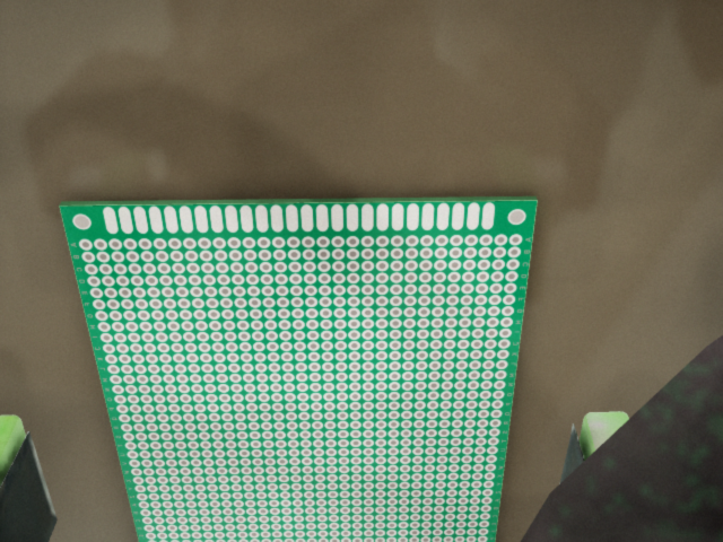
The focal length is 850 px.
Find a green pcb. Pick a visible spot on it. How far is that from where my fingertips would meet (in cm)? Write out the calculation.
Where the fingertips would meet: at (307, 399), depth ≈ 14.9 cm
Green pcb: at (203, 330), depth ≈ 15.6 cm
Ahead = object depth - fingertip depth = 15.6 - 14.9 = 0.7 cm
Right of the fingertips ≈ -2.0 cm
Down from the fingertips ≈ -1.2 cm
Distance = sqrt(ahead^2 + right^2 + down^2) = sqrt(0.7^2 + (-2.0)^2 + (-1.2)^2) = 2.4 cm
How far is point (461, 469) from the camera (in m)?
0.178
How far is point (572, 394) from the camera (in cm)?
16.9
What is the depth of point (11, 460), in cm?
12.8
